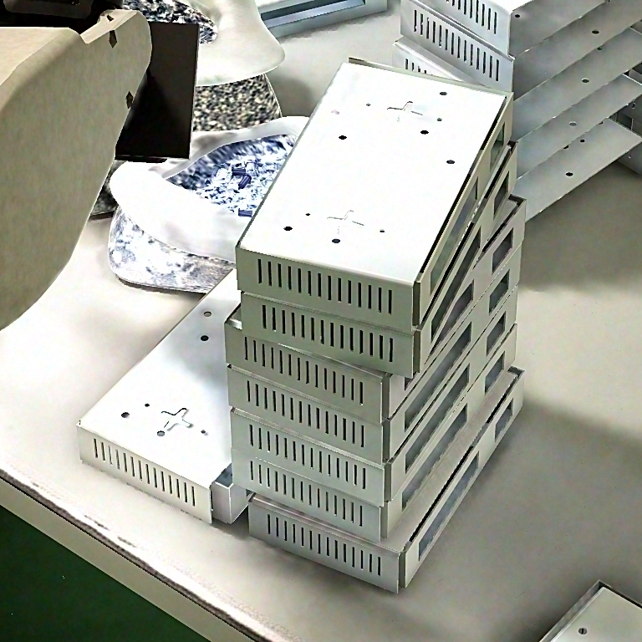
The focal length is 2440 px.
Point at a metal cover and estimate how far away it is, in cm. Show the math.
Position in the image: (374, 390)
Edges: (224, 328), (381, 402)
Span in the image = sqrt((381 - 224)^2 + (402 - 328)^2) = 174 px
Actual span ≈ 8.1 cm
Distance from the camera = focal length * actual span / span in the image = 2440 * 8.1 / 174 = 113.6 cm
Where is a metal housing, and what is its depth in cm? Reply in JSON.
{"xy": [193, 394], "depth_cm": 121.6}
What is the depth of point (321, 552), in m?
1.165
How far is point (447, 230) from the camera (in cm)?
105.2
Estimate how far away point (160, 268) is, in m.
1.309
